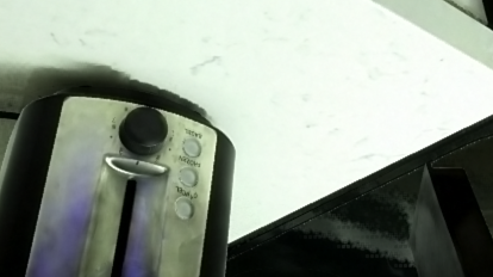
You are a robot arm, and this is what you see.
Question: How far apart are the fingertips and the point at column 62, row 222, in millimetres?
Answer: About 232 mm

